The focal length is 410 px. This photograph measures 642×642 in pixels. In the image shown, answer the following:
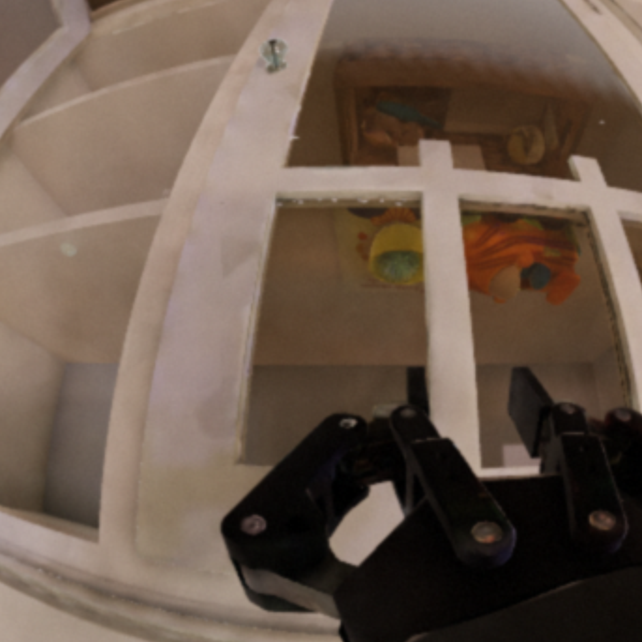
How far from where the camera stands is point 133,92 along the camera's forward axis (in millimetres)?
532

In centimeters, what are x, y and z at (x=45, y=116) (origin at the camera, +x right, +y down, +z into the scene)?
(-49.2, -35.1, 55.5)

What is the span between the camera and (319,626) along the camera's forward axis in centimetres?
17.9

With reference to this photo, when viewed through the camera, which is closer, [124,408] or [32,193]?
[124,408]

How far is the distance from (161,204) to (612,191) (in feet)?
1.31

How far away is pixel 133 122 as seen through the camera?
58.6 cm

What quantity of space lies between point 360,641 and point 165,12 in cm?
97.8

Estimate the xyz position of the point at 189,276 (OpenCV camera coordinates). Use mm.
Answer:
(-87, -30, 266)

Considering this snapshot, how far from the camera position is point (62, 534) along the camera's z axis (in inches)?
8.81

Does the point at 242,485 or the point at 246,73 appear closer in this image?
the point at 242,485

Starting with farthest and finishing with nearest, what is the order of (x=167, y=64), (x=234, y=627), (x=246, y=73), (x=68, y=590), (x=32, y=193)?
(x=167, y=64) > (x=32, y=193) > (x=246, y=73) > (x=68, y=590) > (x=234, y=627)

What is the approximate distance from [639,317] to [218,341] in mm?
269

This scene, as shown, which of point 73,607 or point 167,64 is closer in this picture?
point 73,607

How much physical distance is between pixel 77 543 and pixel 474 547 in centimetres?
27.2

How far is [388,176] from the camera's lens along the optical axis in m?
0.28

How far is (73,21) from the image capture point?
603 millimetres

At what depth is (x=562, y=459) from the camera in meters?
0.09

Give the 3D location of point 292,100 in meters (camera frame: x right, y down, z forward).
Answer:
(-0.032, -0.199, 0.339)

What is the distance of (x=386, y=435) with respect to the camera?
0.397 ft

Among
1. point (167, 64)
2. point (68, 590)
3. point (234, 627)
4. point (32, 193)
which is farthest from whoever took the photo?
point (167, 64)

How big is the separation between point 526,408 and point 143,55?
98.7cm

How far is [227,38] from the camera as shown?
0.71 metres

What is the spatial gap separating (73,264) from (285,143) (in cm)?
31.7
